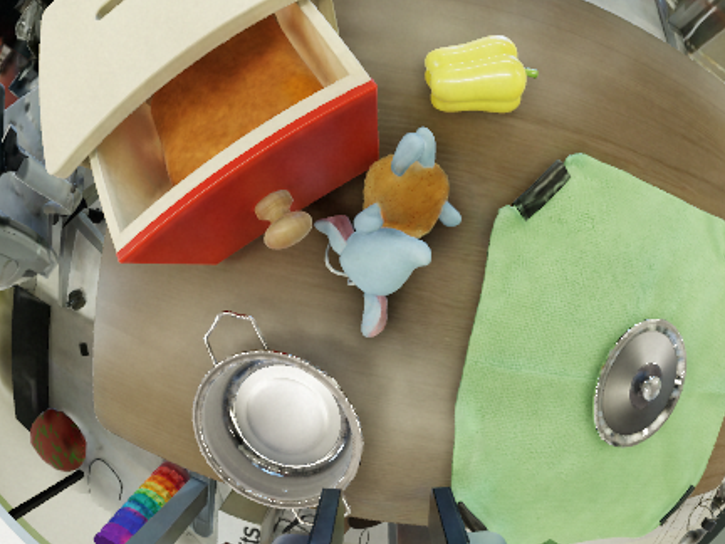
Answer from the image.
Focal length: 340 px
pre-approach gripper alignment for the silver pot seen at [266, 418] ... 7 cm left, 0 cm up
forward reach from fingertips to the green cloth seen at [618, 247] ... 8 cm
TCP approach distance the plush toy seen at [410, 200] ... 5 cm
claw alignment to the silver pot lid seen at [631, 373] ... 17 cm right, 2 cm up
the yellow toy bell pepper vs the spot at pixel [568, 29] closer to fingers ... The yellow toy bell pepper
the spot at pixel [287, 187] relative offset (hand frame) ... 4 cm left, 13 cm up, 3 cm forward
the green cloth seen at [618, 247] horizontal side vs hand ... Right
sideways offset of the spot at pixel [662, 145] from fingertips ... 23 cm right
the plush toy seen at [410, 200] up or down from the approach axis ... Up
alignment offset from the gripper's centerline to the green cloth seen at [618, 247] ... 16 cm right, 11 cm up
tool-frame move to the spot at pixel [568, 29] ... 15 cm right, 29 cm up, 8 cm forward
